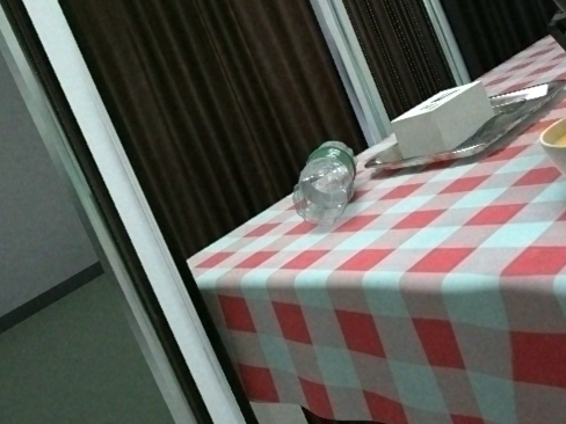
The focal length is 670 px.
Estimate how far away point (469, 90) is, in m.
0.836
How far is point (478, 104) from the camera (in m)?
0.843
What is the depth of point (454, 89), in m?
0.873
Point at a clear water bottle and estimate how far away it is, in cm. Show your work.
Pixel: (314, 205)
Endpoints: (302, 170), (351, 196)
Span in pixels = sqrt((351 - 302)**2 + (196 - 170)**2) = 55 px
True span ~ 6.2 cm
Depth = focal length * true span / span in pixels = 670 * 6.2 / 55 = 75.5 cm
